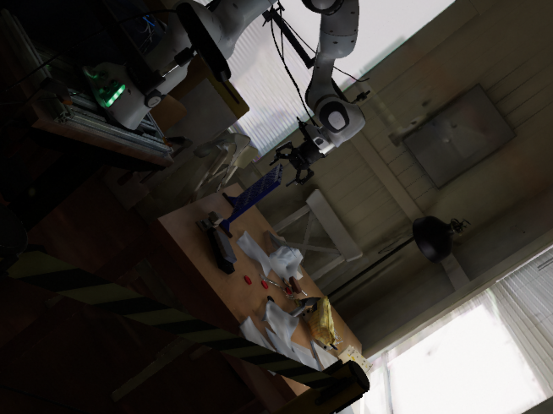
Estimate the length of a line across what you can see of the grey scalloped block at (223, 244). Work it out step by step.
Actual span ≈ 11.1 cm
Edges: (217, 229), (231, 264)
Apparent span = √((231 - 217)² + (264 - 229)²) = 38 px
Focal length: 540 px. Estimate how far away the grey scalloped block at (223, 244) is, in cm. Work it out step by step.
Depth = focal length · actual span / apparent span = 540 · 11.1 / 38 = 157.7 cm
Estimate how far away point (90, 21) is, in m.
1.550
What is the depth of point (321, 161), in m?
2.887
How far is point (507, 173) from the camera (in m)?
2.753
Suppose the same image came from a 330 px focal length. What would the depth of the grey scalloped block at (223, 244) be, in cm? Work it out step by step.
Depth = focal length · actual span / apparent span = 330 · 11.1 / 38 = 96.4 cm
